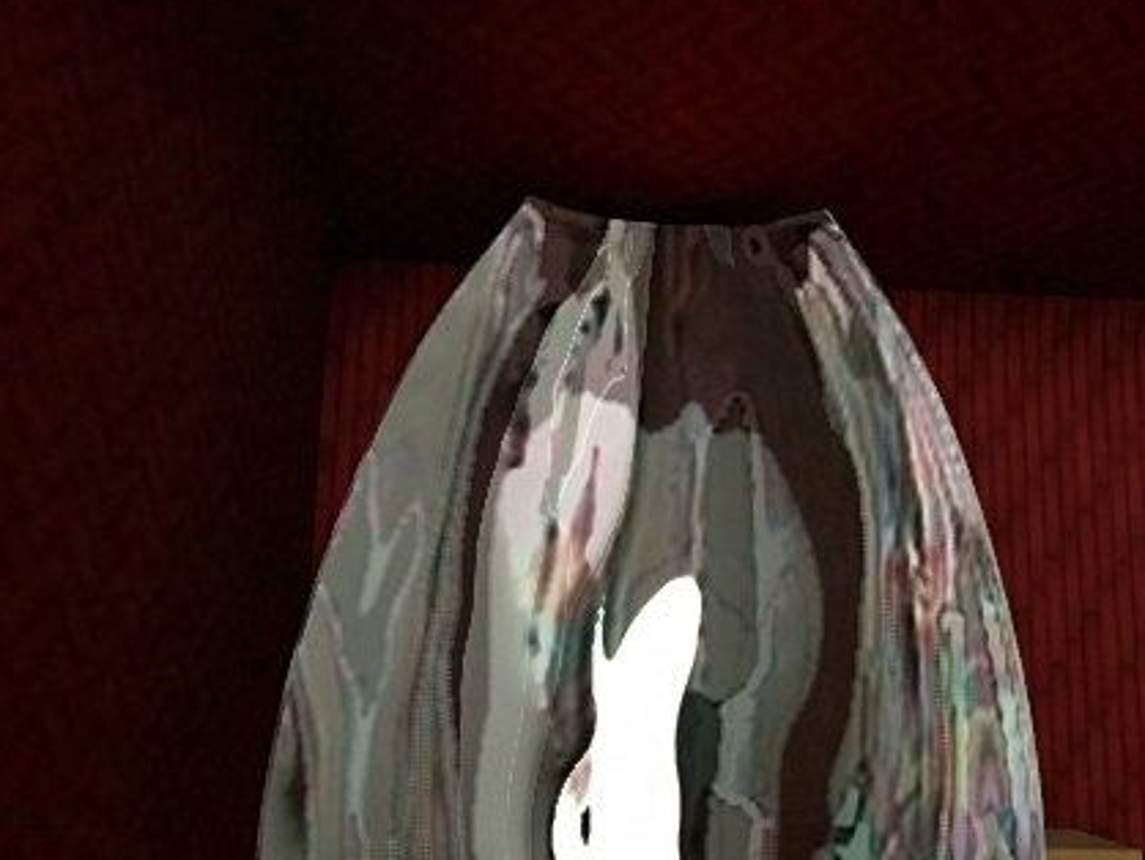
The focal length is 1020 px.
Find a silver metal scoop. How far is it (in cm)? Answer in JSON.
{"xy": [584, 628], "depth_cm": 18.8}
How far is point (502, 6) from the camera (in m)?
0.17
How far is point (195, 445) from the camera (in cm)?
17.0
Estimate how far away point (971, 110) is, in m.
0.19
